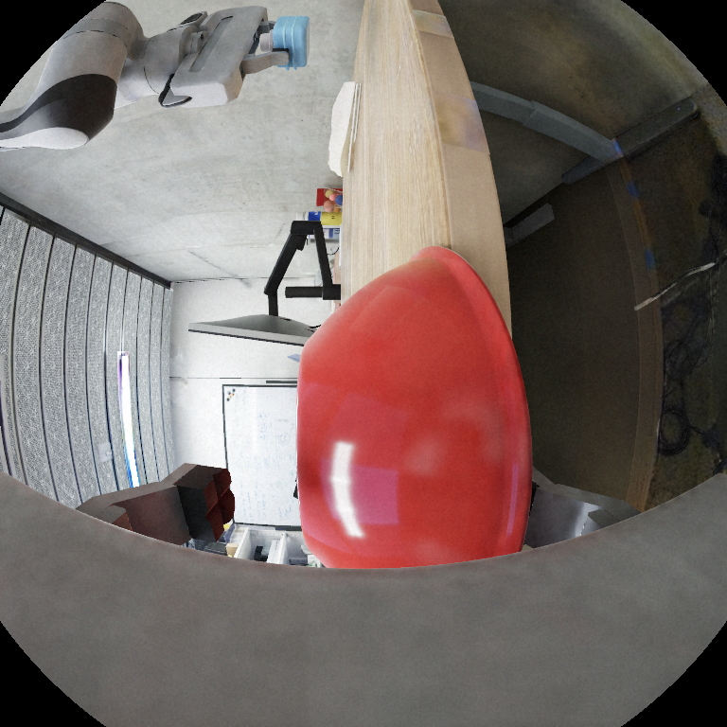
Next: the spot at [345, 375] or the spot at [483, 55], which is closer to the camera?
the spot at [345, 375]

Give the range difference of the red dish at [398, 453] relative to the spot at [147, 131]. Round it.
-22 inches

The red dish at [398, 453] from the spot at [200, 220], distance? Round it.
68 inches

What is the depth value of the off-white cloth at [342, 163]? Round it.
18 inches

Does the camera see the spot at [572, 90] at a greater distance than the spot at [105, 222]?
no

